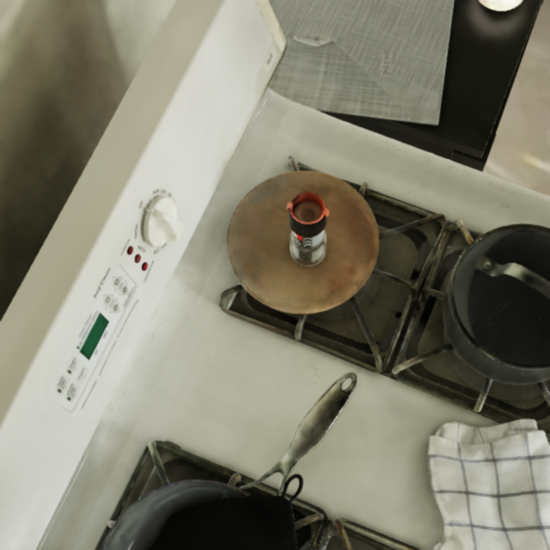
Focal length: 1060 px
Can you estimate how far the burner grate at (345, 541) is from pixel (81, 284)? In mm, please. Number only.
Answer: 401
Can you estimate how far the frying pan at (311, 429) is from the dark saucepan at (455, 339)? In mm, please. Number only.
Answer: 192
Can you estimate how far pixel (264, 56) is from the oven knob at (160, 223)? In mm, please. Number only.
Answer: 261
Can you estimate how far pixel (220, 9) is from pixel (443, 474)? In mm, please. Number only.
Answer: 553
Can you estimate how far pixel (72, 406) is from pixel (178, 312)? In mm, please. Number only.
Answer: 256
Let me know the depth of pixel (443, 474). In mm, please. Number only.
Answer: 1163
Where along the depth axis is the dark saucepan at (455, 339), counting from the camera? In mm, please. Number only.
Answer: 1164
